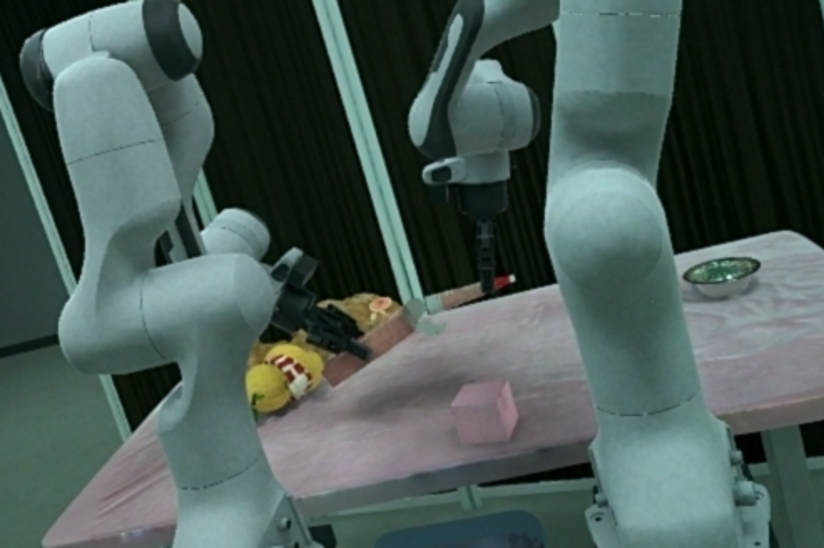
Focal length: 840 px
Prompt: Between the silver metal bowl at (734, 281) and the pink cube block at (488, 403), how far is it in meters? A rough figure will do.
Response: Approximately 0.6 metres.

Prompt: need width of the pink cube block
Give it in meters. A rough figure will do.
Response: That'd be about 0.1 metres.

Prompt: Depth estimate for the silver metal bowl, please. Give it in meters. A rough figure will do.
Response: Its depth is about 1.5 metres.

